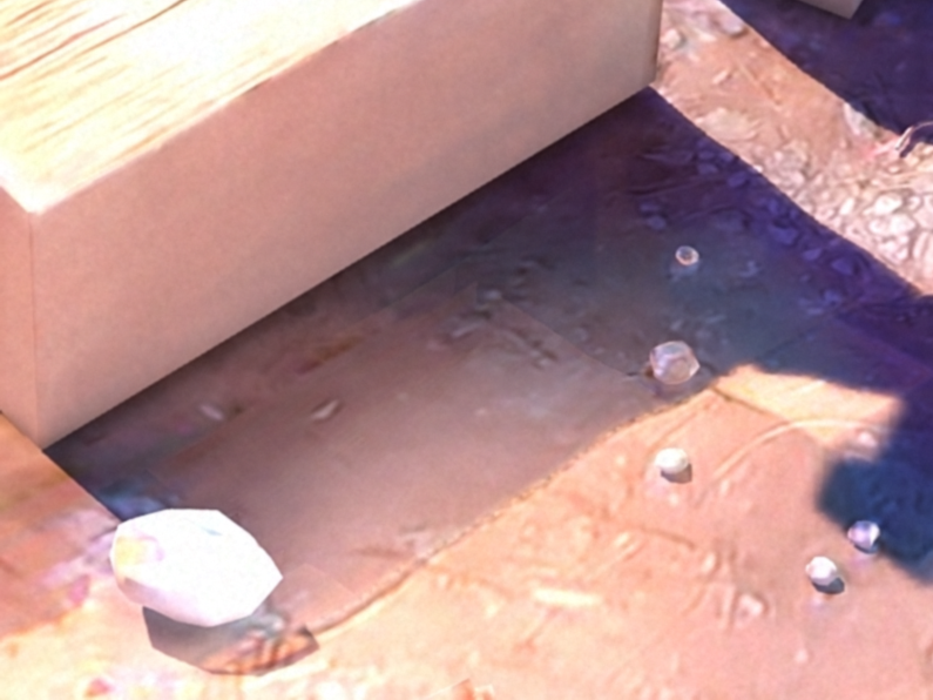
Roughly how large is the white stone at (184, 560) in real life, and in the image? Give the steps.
Actual size ≈ 5.7 cm
Edges: (117, 532), (266, 595)
Apparent size = √((266 - 117)² + (595 - 532)²) = 162 px
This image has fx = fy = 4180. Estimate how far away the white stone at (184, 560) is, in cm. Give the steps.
Distance from the camera = focal length · actual size / apparent size = 4180 · 5.7 / 162 = 147.1 cm
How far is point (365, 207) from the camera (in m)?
1.59
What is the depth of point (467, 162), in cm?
162.6
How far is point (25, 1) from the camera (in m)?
1.51
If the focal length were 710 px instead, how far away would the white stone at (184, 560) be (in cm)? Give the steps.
Distance from the camera = focal length · actual size / apparent size = 710 · 5.7 / 162 = 25.0 cm
